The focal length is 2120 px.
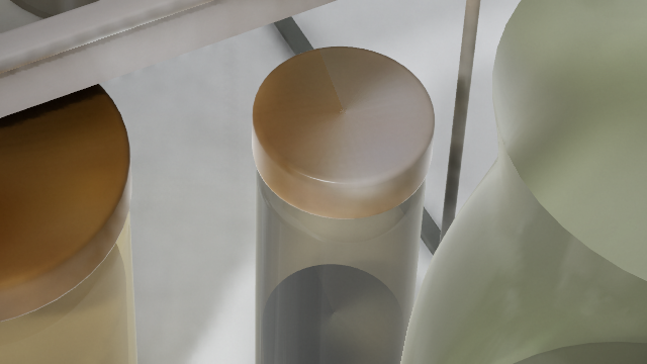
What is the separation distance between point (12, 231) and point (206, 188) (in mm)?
178

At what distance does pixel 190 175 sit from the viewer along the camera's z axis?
72.5cm

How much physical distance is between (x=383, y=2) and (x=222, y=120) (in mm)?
82

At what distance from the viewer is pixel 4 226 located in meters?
0.549

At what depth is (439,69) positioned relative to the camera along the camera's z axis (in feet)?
2.492

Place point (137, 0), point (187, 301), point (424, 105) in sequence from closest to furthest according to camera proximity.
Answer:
point (137, 0)
point (424, 105)
point (187, 301)

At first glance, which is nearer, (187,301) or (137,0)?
(137,0)

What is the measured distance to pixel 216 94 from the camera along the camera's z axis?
74.9 cm

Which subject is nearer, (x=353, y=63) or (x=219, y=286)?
(x=353, y=63)

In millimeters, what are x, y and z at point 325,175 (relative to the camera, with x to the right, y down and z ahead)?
(0, -2, 563)

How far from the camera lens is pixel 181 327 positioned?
2.243 feet

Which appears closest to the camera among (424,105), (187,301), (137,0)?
(137,0)

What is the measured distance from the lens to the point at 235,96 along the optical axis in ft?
2.455

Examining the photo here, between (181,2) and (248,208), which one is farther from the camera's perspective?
(248,208)

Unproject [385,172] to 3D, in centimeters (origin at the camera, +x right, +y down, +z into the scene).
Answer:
(1.7, -0.3, 56.4)

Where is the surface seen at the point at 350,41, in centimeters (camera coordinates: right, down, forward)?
(1.0, -5.1, 76.7)

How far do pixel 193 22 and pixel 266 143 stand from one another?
1.50 inches

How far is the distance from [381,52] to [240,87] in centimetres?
5.4

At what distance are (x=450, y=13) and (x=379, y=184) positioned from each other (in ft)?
0.736

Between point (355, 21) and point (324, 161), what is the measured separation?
214 millimetres

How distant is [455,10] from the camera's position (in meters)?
0.778

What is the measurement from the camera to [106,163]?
56.4cm

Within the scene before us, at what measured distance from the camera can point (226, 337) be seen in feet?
2.237
